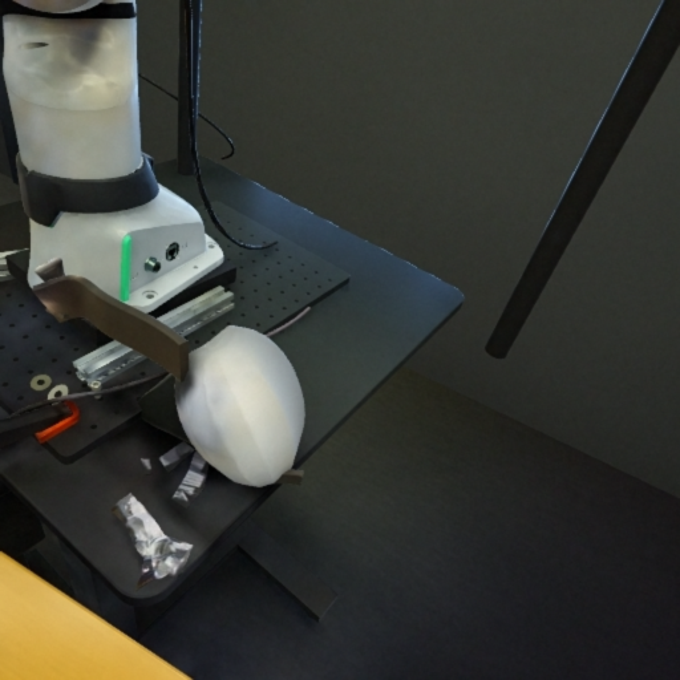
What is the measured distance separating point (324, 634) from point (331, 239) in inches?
39.62

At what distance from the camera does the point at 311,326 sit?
689mm

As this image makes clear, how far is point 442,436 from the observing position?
74.88 inches

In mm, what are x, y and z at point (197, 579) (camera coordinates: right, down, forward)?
(-343, 576, 1256)

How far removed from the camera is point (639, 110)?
1.660 feet

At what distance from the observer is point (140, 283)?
1.910 ft

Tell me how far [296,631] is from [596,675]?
31.45 inches

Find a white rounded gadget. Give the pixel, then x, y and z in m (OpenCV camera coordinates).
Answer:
(242, 437), at (-0.077, 0.077, 0.410)

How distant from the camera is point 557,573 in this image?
61.96 inches

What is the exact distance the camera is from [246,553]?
133.2 centimetres

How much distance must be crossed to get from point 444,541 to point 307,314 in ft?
3.740

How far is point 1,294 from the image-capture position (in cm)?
61.0

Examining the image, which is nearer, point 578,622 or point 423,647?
point 423,647

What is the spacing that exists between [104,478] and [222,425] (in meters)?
0.150

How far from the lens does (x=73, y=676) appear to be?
0.316 meters

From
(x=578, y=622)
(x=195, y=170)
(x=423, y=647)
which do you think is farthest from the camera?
(x=578, y=622)

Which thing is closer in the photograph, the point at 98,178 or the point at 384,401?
the point at 98,178

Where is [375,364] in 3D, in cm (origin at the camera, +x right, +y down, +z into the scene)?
(4.4, 3.1, 65.6)
